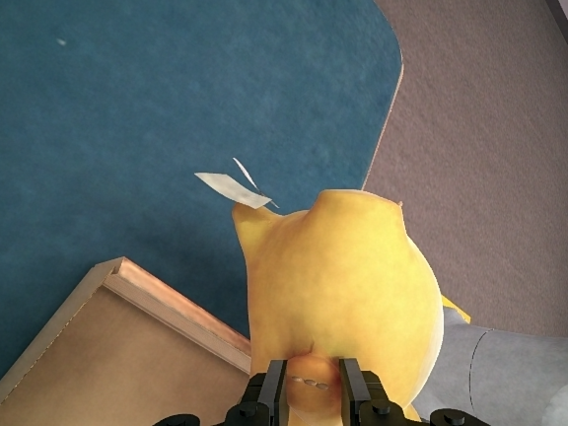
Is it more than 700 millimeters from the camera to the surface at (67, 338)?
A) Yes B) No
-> B) No
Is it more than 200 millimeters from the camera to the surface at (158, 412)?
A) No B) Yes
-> B) Yes
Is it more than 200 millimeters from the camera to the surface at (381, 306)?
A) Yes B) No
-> B) No
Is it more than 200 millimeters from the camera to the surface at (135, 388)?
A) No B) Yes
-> B) Yes
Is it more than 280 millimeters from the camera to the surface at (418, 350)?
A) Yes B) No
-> B) No
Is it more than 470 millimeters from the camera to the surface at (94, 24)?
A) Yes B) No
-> B) No
